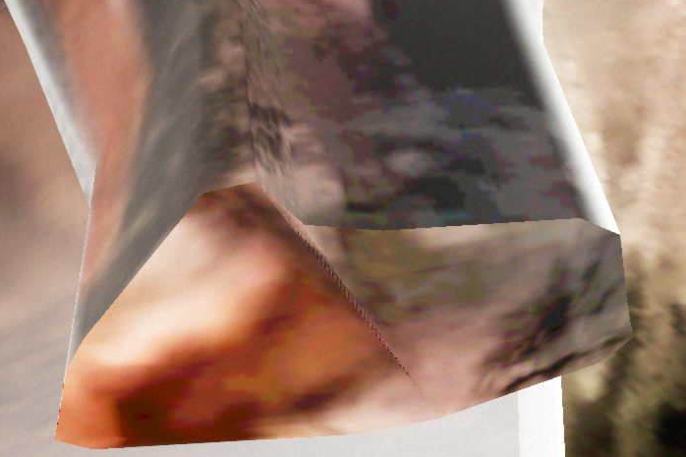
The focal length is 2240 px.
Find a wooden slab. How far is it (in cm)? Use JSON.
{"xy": [443, 225], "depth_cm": 31.7}
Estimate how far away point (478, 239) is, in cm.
32.0
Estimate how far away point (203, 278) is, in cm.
32.4
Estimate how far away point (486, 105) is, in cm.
33.5
